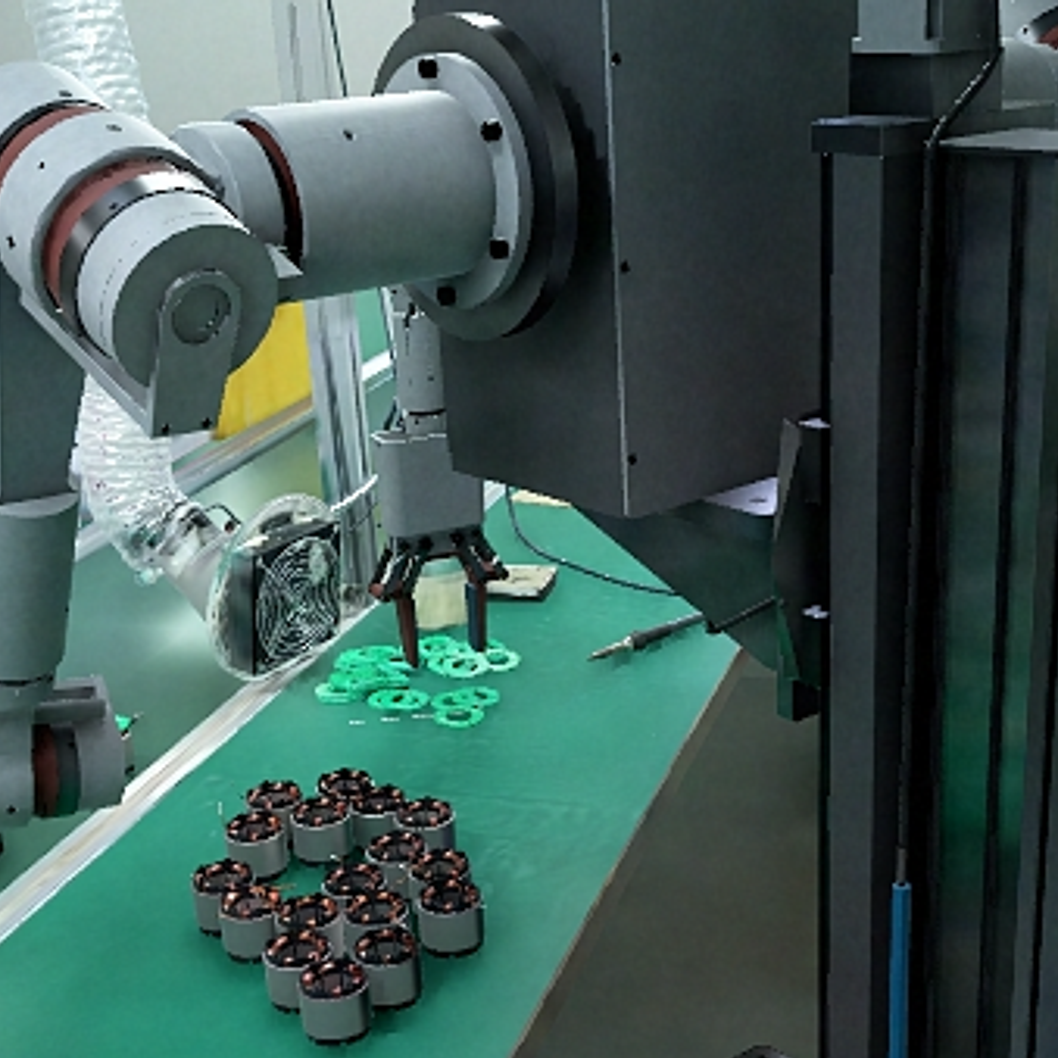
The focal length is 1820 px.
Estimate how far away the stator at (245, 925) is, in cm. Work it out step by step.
Physical size ≈ 5.7 cm
Edges: (233, 960), (262, 883)
Apparent size = √((262 - 233)² + (960 - 883)²) = 82 px
Depth = focal length · physical size / apparent size = 1820 · 5.7 / 82 = 126.5 cm
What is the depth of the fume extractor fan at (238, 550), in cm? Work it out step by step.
Physical size ≈ 18.0 cm
Edges: (190, 502), (327, 639)
Apparent size = √((327 - 190)² + (639 - 502)²) = 194 px
Depth = focal length · physical size / apparent size = 1820 · 18.0 / 194 = 168.9 cm
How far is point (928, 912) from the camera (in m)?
1.059
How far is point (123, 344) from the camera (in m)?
0.795
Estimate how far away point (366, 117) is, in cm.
89.4
